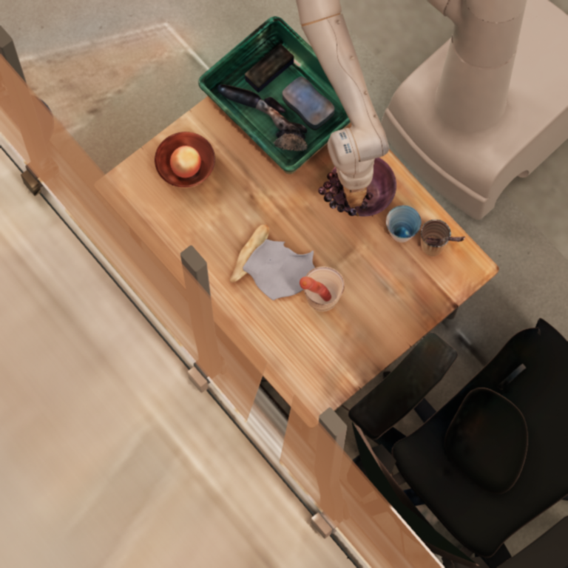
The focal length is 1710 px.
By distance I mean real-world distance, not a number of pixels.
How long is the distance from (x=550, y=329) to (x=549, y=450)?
0.939ft

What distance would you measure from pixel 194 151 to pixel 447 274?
664 millimetres

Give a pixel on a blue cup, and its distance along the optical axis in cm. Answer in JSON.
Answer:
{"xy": [403, 228], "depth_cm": 404.9}

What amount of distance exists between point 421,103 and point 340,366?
0.804 meters

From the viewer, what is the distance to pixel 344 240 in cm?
404.2

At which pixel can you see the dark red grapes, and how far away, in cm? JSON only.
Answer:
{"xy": [329, 196], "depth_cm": 395.3}

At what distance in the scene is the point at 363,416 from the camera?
12.240 ft

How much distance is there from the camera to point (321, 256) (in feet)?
13.220

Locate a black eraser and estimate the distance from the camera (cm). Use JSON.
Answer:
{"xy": [272, 70], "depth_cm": 413.9}

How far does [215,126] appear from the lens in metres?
4.133

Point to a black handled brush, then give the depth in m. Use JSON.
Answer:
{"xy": [291, 132], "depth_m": 4.076}

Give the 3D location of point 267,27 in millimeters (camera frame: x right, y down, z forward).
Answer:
(-40, -623, 4149)

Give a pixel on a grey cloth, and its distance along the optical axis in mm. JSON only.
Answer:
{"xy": [285, 276], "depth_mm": 3997}

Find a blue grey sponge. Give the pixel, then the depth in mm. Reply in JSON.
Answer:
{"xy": [308, 97], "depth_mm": 4117}

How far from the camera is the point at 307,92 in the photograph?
4121mm

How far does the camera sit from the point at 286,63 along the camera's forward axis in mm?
4148

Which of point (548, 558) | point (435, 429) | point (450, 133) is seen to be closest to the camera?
point (548, 558)

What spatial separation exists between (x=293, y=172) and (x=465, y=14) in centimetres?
57.7

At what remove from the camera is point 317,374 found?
3937 mm

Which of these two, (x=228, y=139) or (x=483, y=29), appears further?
(x=228, y=139)

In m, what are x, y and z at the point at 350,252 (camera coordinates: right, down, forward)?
(0.156, -0.074, 4.033)

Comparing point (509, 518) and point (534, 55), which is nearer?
point (509, 518)

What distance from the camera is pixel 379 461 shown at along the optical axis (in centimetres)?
375.2
